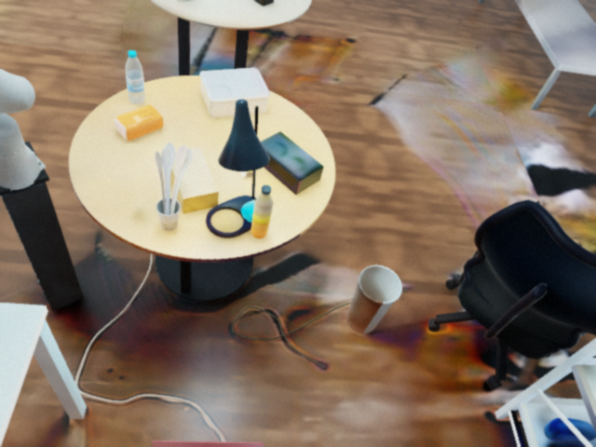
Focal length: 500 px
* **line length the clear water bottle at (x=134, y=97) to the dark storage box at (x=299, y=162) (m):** 0.75
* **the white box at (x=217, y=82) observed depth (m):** 2.10
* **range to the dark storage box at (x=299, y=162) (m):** 1.90
